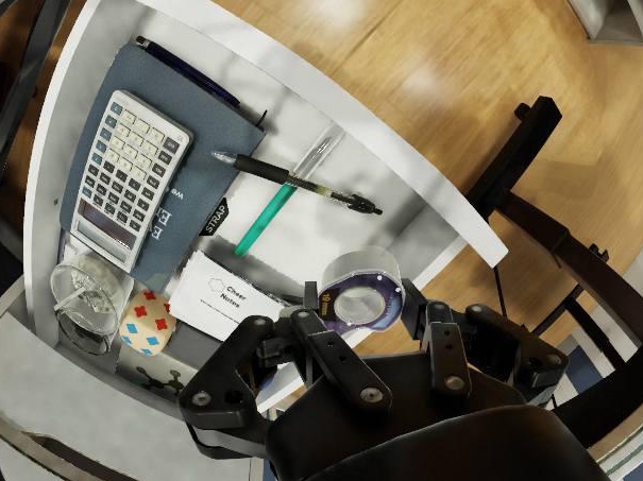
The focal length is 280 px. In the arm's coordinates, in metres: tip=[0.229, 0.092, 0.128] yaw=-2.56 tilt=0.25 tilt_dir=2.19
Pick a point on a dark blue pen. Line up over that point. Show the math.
Dark blue pen: at (185, 68)
Where the gripper would land: (339, 228)
Gap right in the image ≈ -0.117 m
Gap up in the image ≈ 0.138 m
Image right, in the arm's axes = (cos(yaw), sin(yaw)) = (cos(-2.56), sin(-2.56)) = (-0.836, -0.549)
Image up, in the arm's axes = (-sin(yaw), cos(yaw)) = (0.549, -0.836)
Move = gap right × image right + gap up × image up = -0.117 × (-0.836, -0.549) + 0.138 × (0.549, -0.836) = (0.174, -0.051) m
New position = tip + move = (0.229, 0.092) + (0.174, -0.051) = (0.403, 0.041) m
Distance to move = √(0.174² + (-0.051)²) = 0.181 m
Lined up before moving (within 0.02 m)? 0.181 ≥ 0.02, so no
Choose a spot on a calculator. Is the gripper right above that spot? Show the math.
Calculator: at (116, 198)
Where the gripper would land: (339, 228)
Gap right in the image ≈ -0.173 m
Gap up in the image ≈ 0.052 m
Image right, in the arm's axes = (cos(yaw), sin(yaw)) = (cos(-2.56), sin(-2.56)) = (-0.836, -0.549)
Image up, in the arm's axes = (-sin(yaw), cos(yaw)) = (0.549, -0.836)
Move = gap right × image right + gap up × image up = -0.173 × (-0.836, -0.549) + 0.052 × (0.549, -0.836) = (0.173, 0.052) m
New position = tip + move = (0.229, 0.092) + (0.173, 0.052) = (0.402, 0.144) m
Distance to move = √(0.173² + 0.052²) = 0.181 m
Lined up (within 0.02 m)? 0.181 ≥ 0.02, so no
